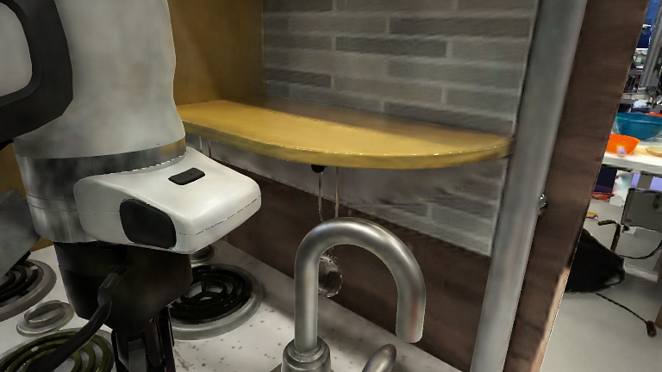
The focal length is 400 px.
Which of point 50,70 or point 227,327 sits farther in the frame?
point 227,327

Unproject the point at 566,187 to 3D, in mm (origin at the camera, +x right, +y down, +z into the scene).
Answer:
(172, 1, 293)

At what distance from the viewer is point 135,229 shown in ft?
0.660

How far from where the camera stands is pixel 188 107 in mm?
357

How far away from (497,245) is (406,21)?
0.611 feet

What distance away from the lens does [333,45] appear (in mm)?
364

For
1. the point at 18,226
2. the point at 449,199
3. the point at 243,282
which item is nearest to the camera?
the point at 18,226

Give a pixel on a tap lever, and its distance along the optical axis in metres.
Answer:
(387, 357), 0.337 metres

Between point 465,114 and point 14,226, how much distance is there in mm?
299

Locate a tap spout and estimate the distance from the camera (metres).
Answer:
(310, 248), 0.282 metres

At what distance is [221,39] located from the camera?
38.0 cm

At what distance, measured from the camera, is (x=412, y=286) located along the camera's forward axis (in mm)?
255

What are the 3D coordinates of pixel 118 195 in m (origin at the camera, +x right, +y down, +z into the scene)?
(-0.104, 0.004, 0.197)

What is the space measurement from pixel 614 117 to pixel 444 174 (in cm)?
11.8

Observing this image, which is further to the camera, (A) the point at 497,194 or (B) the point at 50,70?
(A) the point at 497,194

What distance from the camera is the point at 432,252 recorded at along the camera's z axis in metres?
0.384

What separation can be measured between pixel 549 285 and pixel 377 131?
0.611 ft

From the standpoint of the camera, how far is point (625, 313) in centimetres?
137.0

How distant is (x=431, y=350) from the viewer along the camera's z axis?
0.417 metres
